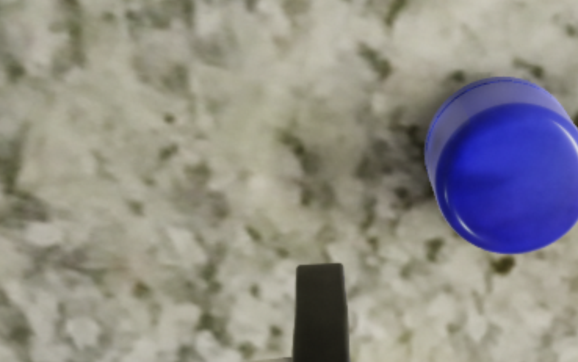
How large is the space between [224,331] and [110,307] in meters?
0.025

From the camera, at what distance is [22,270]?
23.2 cm

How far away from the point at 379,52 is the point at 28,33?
2.73 inches

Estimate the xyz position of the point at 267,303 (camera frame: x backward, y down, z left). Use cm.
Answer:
(-23.3, 2.6, 0.5)

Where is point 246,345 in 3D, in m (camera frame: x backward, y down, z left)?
(-0.236, 0.036, 0.009)

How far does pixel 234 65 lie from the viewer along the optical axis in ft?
0.710

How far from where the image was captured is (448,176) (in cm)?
19.8

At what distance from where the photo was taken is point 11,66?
21.8 centimetres

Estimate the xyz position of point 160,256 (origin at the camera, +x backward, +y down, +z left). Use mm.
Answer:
(-230, 16, 27)

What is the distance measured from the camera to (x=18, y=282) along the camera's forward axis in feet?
0.765

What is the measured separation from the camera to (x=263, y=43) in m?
0.215

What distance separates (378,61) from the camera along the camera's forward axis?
0.215m

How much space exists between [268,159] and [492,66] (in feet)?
0.161

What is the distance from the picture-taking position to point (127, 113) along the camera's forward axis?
0.220 meters

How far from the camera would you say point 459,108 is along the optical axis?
20.6 cm

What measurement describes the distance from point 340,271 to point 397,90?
6.6cm

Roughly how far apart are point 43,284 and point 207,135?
0.049m

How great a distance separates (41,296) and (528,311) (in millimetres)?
105
